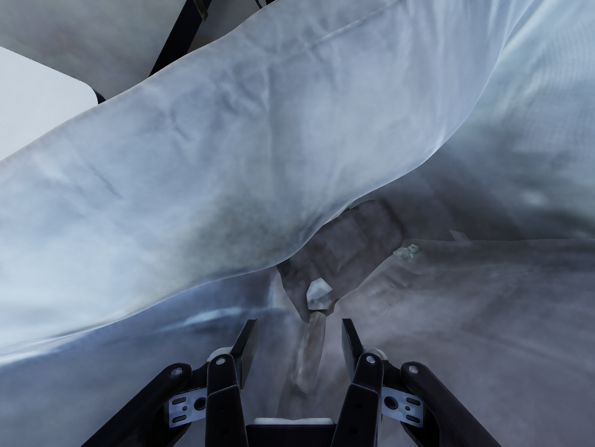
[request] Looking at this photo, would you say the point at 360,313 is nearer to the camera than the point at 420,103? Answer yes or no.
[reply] No
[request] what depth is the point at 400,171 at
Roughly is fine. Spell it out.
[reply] Four inches
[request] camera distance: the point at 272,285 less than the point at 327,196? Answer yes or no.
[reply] No
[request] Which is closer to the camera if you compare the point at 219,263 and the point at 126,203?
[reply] The point at 126,203
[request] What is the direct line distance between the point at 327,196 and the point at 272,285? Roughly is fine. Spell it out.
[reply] Ten inches
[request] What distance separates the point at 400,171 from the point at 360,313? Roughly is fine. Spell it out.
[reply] Twelve inches
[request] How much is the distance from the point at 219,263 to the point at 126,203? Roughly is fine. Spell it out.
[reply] Two inches
